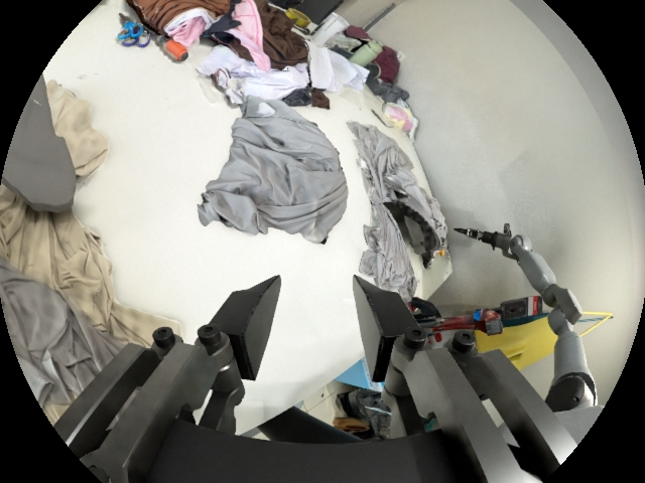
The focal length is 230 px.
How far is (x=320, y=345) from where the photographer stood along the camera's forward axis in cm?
40.3

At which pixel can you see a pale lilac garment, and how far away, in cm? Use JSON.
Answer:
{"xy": [284, 84], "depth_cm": 42.8}

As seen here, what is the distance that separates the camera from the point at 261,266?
366 mm

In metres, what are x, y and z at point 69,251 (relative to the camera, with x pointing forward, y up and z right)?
(0.153, -0.012, -0.320)

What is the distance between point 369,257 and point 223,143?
1.363ft

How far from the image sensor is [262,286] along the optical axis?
0.091m

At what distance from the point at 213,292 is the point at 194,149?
0.244m

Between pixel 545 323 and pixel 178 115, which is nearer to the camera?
pixel 178 115

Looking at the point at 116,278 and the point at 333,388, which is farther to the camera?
the point at 333,388

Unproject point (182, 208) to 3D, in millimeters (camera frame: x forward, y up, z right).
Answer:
(297, 50, -214)

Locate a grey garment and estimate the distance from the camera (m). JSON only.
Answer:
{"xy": [301, 172], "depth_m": 0.373}

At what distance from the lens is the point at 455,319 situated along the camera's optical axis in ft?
1.672

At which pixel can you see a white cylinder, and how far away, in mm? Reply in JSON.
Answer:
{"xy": [318, 37], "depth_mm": 650}

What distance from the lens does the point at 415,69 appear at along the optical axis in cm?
91.3

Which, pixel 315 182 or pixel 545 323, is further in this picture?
pixel 545 323

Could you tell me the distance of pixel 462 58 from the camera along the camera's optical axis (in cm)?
71.3

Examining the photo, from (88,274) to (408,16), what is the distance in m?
1.750

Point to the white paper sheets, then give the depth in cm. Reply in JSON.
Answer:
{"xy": [323, 63], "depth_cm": 57.5}

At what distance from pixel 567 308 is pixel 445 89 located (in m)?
1.082

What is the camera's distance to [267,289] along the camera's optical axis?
8.7 cm

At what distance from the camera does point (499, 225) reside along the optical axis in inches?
31.59
